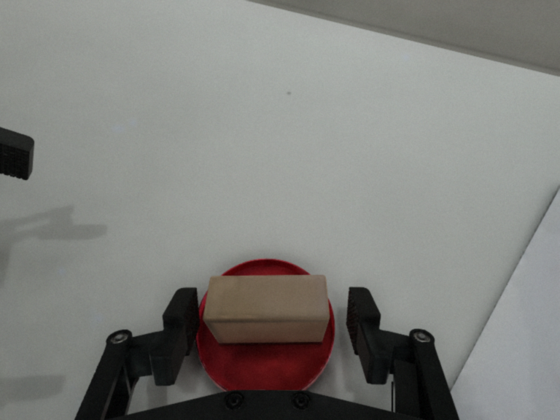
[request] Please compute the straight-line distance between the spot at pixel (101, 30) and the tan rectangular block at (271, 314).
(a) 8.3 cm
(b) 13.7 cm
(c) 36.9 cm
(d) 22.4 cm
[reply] c
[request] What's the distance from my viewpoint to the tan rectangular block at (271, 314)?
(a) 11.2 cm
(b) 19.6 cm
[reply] a
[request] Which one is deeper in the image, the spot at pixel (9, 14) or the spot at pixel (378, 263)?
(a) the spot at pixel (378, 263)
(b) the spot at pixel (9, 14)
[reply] b
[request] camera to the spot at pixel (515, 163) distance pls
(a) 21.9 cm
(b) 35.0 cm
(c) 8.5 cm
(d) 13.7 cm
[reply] a
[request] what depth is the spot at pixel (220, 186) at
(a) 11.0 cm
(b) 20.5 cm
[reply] b
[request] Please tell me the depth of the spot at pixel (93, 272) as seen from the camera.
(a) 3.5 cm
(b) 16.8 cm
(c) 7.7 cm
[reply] b
